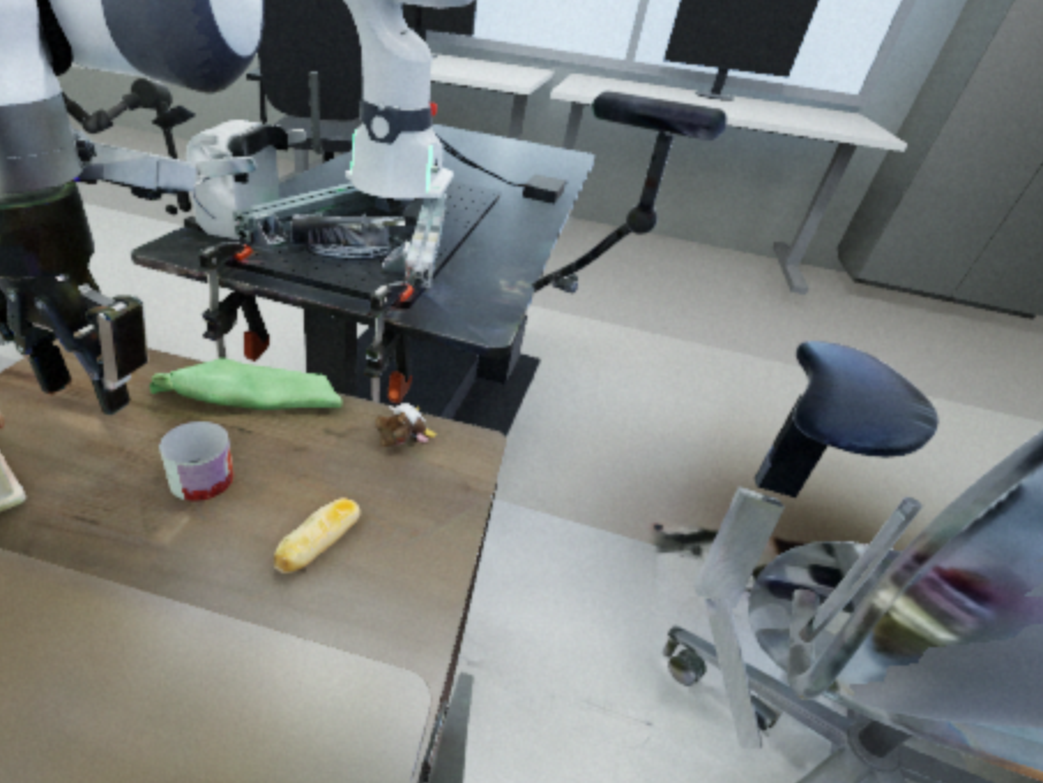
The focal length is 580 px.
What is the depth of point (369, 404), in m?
0.750
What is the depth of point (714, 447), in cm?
191.8
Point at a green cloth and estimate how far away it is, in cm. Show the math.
Pixel: (307, 388)
Opposite edges: (161, 373), (340, 398)
Apparent size = √((340 − 161)² + (398 − 373)²) = 181 px
Physical size ≈ 20.8 cm
Distance = focal length × physical size / apparent size = 580 × 20.8 / 181 = 66.7 cm
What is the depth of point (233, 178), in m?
0.886
